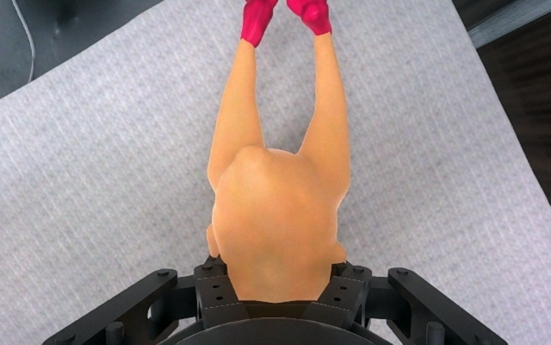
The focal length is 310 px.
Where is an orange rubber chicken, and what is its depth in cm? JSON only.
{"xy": [303, 196], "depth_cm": 13.2}
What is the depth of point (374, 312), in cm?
13.6
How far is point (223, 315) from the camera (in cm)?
9.1
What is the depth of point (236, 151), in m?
0.160
